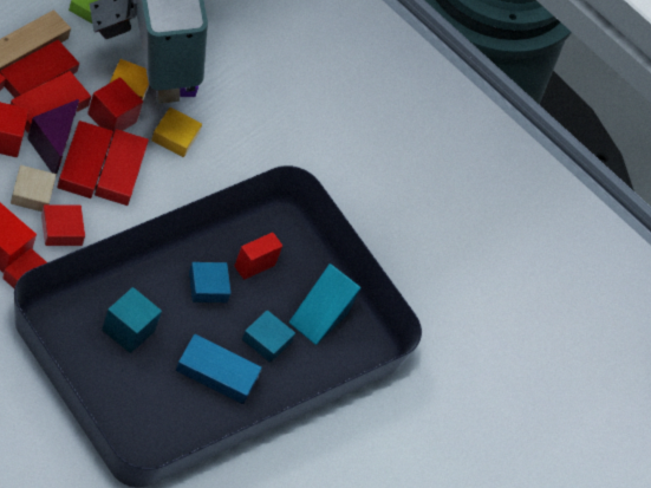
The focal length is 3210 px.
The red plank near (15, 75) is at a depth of two hundred fifty-three centimetres.
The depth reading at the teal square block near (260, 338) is two hundred forty-four centimetres.
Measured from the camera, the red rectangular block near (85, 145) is two hundred fifty centimetres away.
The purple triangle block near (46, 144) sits two hundred forty-nine centimetres from the camera.
